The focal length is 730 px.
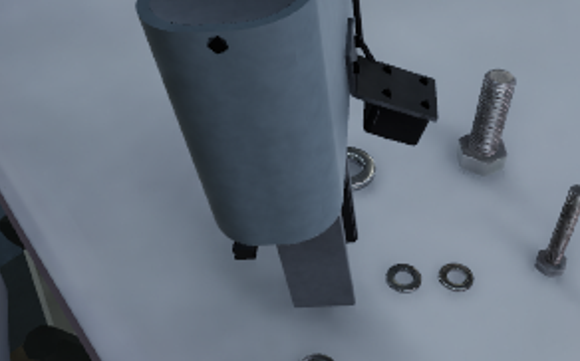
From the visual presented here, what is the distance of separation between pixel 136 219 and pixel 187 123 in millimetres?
219

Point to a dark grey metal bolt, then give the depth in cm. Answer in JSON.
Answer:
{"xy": [559, 242], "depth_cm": 37.8}

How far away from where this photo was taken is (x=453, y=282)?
38.9 cm

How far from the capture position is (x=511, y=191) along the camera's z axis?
44.3 cm

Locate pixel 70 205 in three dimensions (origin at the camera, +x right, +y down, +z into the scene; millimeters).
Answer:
(-121, 14, 431)

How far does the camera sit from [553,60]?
555 millimetres

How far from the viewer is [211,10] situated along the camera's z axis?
0.196 metres

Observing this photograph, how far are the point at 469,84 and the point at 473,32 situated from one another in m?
0.074

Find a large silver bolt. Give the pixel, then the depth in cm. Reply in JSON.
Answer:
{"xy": [477, 149], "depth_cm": 44.8}

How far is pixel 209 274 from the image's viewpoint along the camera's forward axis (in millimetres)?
394

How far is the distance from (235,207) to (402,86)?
9.6 cm

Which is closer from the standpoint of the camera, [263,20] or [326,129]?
[263,20]

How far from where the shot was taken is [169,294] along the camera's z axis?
38.4 centimetres

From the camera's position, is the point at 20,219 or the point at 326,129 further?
the point at 20,219

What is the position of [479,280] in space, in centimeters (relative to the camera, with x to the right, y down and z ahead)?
(10.4, 5.5, 39.0)

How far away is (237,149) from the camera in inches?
8.47

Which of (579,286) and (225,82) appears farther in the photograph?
(579,286)

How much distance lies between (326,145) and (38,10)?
42.3 centimetres

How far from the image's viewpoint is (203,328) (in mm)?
368
